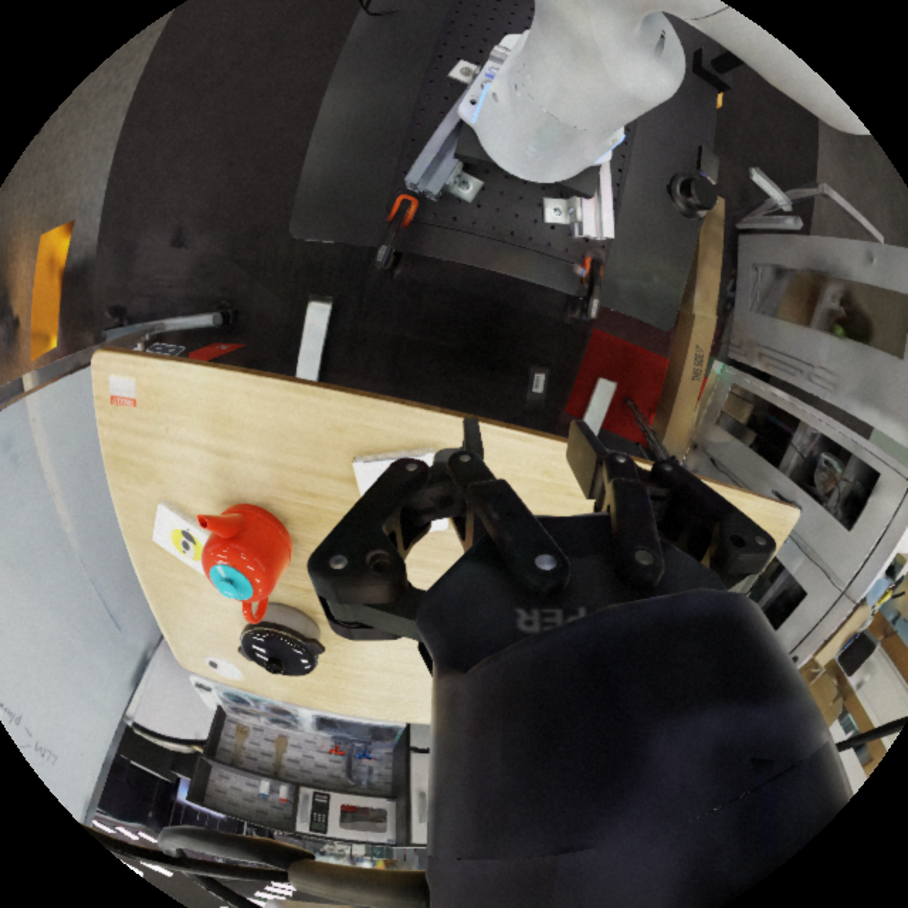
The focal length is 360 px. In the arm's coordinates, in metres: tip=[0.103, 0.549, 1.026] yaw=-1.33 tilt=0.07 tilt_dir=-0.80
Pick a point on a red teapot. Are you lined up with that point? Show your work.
Red teapot: pixel (247, 549)
Where the gripper would land: (445, 307)
Error right in the image ~ -0.248 m
Error up in the image ~ -0.174 m
Image right, in the arm's axes = (cos(yaw), sin(yaw)) = (cos(-1.33), sin(-1.33)) = (0.238, -0.971)
Image up, in the arm's axes = (-sin(yaw), cos(yaw)) = (0.971, 0.238)
Move = error right * image right + error up * image up = -0.248 * (0.238, -0.971) + (-0.174) * (0.971, 0.238) = (-0.228, 0.199) m
Target = tip + move = (0.103, 0.549) + (-0.228, 0.199) = (-0.125, 0.748) m
Distance to move = sqrt((-0.228)**2 + 0.199**2) = 0.303 m
Lined up (within 0.02 m)? 0.303 >= 0.02, so no
